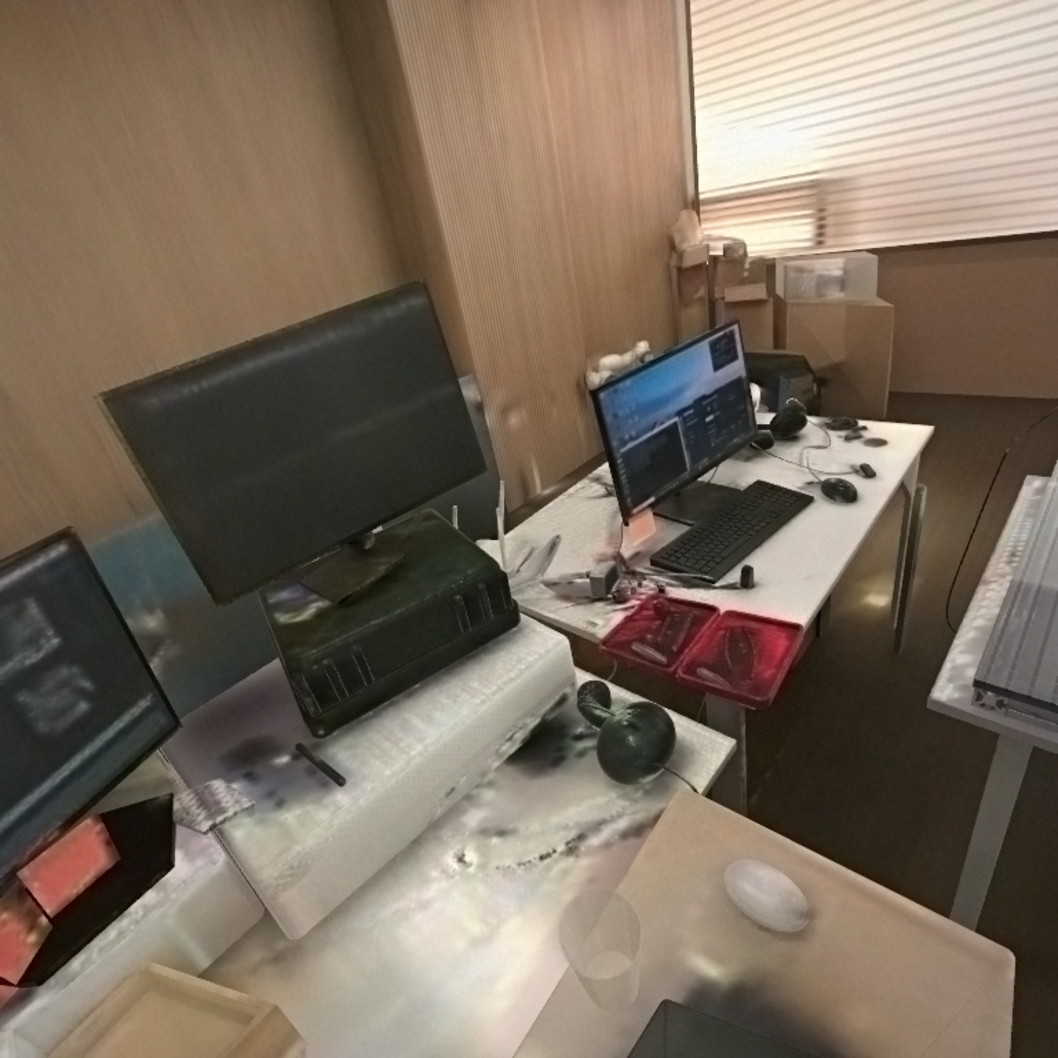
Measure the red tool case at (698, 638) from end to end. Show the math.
Physical size ≈ 31.3 cm
Endpoints: (627, 615), (787, 669)
Size in pixels = sqrt((787 - 627)^2 + (669 - 615)^2) = 169 px
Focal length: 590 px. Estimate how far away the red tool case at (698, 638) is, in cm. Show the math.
Distance = focal length * physical size / size in pixels = 590 * 31.3 / 169 = 109.3 cm
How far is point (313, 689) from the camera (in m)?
0.839
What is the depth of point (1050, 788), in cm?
143.9
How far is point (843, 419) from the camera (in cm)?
177.7
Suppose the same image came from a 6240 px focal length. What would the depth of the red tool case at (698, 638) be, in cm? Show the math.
Distance = focal length * physical size / size in pixels = 6240 * 31.3 / 169 = 1155.7 cm
